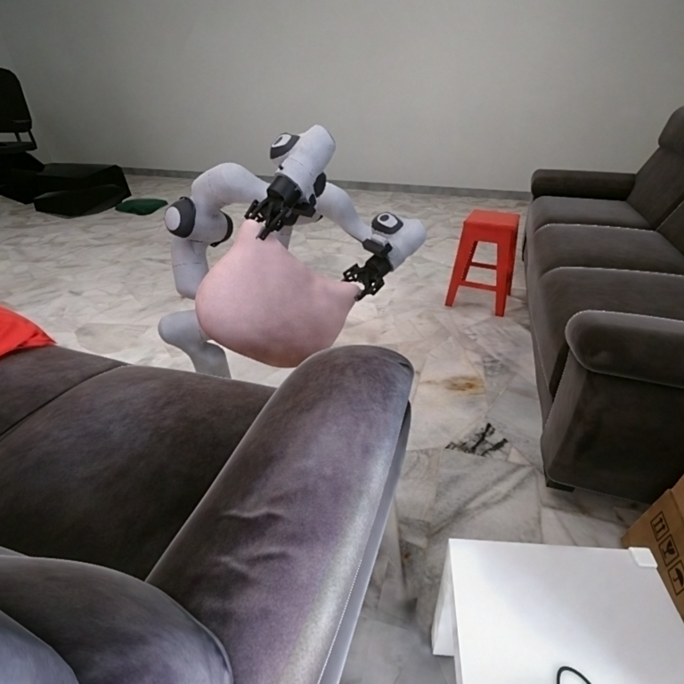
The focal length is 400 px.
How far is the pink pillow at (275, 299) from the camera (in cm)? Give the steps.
Real size ≈ 29.1 cm
Opposite edges: (240, 355), (300, 261)
Apparent size = √((300 − 240)² + (355 − 261)²) = 112 px
Distance from the camera = focal length × real size ÷ apparent size = 400 × 29.1 ÷ 112 = 103.9 cm
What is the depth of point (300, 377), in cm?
74.8
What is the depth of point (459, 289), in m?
2.347
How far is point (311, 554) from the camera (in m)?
0.460
